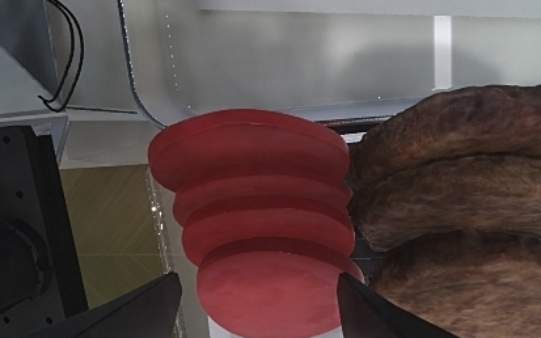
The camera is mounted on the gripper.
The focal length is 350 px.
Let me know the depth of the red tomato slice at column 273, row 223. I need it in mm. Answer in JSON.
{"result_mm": 148}
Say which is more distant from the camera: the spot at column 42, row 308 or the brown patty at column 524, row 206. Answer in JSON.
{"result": "spot at column 42, row 308"}
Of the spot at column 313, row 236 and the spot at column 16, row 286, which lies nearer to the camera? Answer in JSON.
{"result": "spot at column 313, row 236"}
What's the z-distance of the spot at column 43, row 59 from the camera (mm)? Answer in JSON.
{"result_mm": 461}
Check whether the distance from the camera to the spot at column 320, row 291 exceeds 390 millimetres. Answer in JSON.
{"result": false}
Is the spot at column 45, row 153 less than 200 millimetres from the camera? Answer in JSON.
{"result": false}
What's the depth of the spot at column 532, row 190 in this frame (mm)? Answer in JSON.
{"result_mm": 100}
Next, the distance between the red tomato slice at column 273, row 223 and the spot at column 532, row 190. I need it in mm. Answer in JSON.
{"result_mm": 91}
